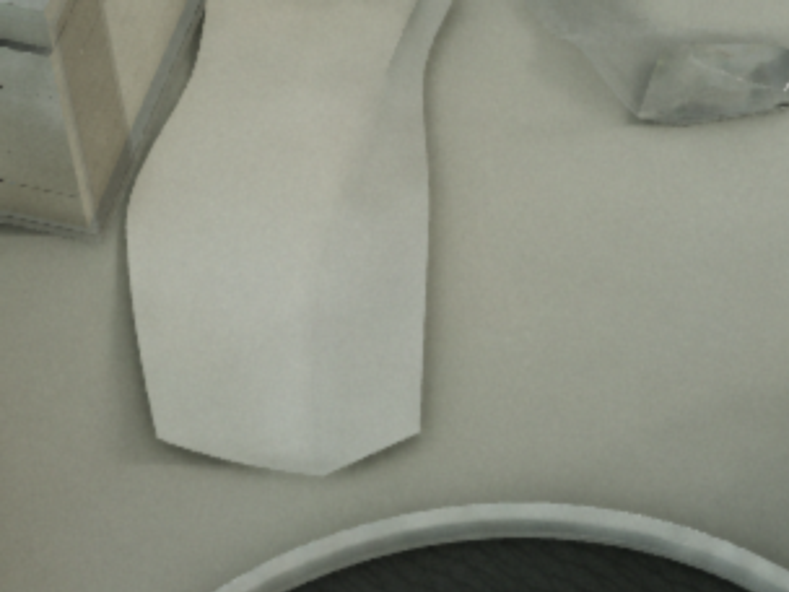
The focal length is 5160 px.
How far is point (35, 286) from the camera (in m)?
2.548
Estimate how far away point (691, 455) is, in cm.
248.7
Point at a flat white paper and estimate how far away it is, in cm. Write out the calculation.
Position in the image: (258, 227)
Edge pixels: (127, 219), (427, 241)
Span in the image = √((427 - 127)² + (241 - 219)²) = 301 px
True span ≈ 15.3 cm
Depth = focal length · true span / span in the image = 5160 · 15.3 / 301 = 262.3 cm
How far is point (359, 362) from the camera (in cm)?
251.1
